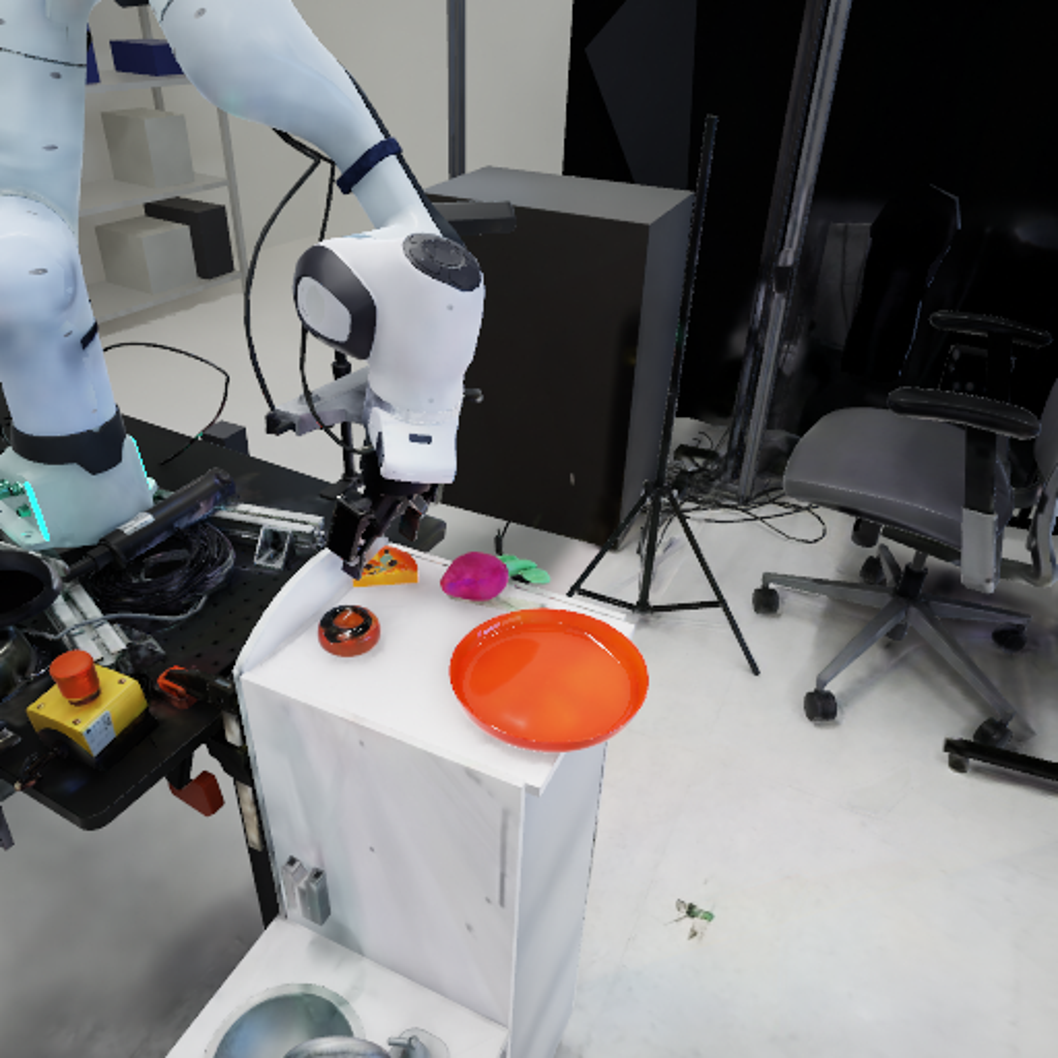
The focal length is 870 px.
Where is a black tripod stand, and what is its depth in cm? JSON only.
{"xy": [643, 606], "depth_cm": 215.7}
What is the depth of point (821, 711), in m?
1.891
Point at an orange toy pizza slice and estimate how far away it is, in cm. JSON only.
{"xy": [403, 565], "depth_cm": 92.9}
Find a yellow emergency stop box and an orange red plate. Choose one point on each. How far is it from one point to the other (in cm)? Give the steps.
Yellow emergency stop box: at (104, 699), depth ≈ 84.0 cm
Orange red plate: at (569, 654), depth ≈ 84.1 cm
Difference across the image ≈ 45.2 cm
Depth difference = 84.1 − 84.0 = 0.1 cm
Distance = √(difference across the image² + depth difference²) = √(45.2² + 0.1²) = 45.2 cm
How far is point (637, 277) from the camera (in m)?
2.060
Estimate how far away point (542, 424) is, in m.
2.365
